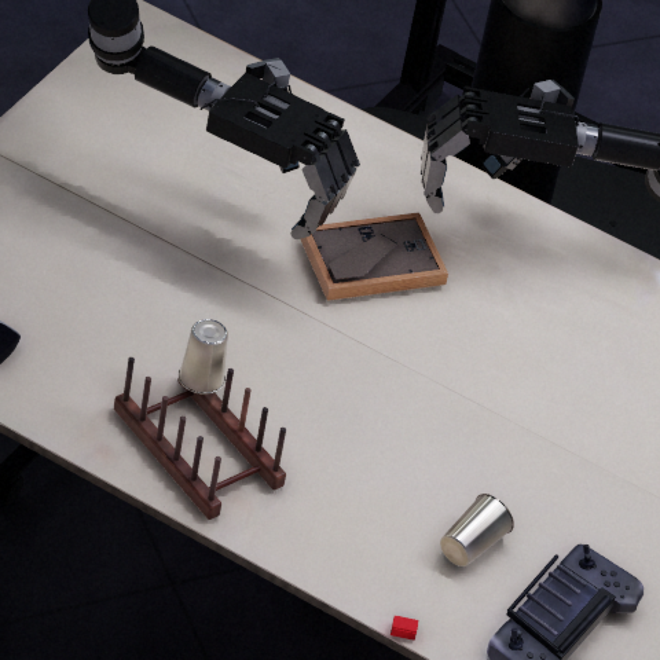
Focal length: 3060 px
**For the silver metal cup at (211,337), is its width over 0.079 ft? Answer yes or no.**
Yes

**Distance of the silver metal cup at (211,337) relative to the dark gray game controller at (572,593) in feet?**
Approx. 1.8 ft

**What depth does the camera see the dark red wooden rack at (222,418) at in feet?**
Approx. 12.7 ft

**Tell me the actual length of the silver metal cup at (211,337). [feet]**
Approx. 0.3 ft

